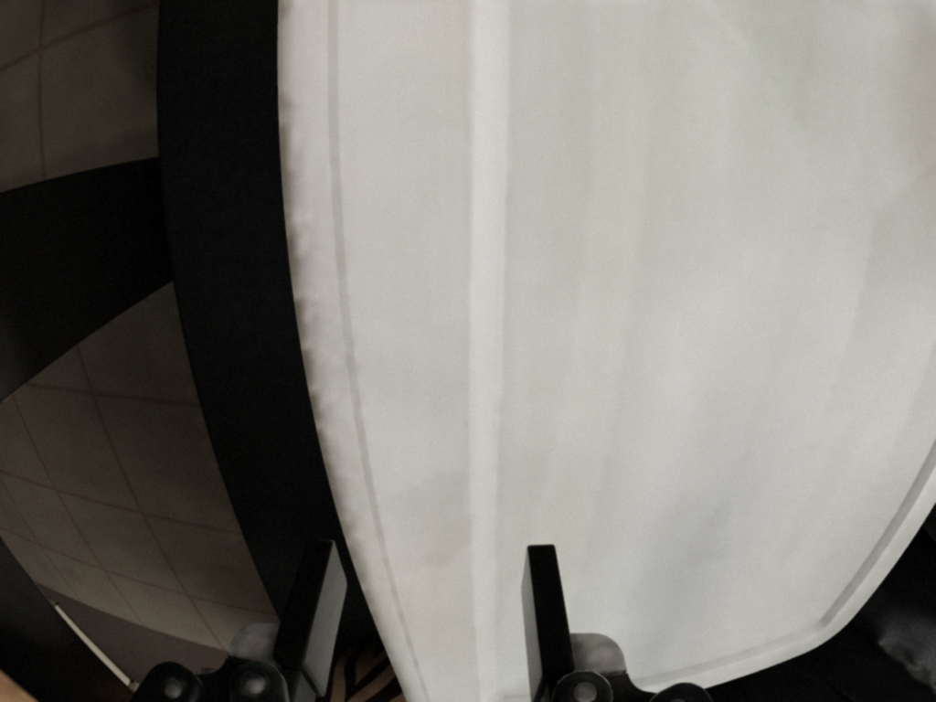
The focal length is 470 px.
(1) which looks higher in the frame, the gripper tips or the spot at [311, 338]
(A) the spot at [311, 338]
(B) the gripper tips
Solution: (A)
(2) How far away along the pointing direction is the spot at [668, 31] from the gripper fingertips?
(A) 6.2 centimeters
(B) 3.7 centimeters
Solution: (A)
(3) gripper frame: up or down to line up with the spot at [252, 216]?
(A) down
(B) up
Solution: (B)
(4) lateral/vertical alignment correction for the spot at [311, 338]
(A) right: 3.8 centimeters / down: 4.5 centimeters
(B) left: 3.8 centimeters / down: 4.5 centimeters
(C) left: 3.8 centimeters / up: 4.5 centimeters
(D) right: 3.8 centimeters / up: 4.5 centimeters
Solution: (C)
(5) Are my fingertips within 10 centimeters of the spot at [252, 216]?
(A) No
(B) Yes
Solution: (A)
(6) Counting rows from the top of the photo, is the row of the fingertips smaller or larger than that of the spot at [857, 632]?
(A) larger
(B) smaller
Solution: (B)
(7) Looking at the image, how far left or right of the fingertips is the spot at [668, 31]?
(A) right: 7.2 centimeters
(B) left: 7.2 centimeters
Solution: (A)
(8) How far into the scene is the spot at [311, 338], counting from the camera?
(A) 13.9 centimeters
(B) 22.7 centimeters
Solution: (A)
